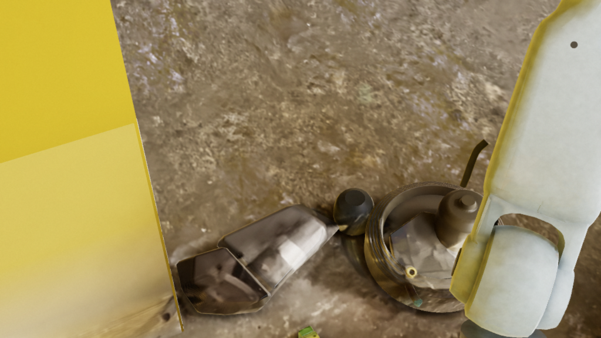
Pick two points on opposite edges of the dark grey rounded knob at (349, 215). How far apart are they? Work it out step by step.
True span ≈ 7.6 cm
Edges: (344, 233), (359, 189)
Span in the image = √((359 − 344)² + (233 − 189)²) = 46 px
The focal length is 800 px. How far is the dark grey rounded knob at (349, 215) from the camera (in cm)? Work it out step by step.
Distance = focal length × true span / span in the image = 800 × 7.6 / 46 = 132.2 cm
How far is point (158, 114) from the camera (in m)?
1.45
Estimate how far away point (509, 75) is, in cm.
151.7
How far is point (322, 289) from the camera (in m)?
1.22
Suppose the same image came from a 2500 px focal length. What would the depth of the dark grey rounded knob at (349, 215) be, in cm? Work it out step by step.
Distance = focal length × true span / span in the image = 2500 × 7.6 / 46 = 413.0 cm
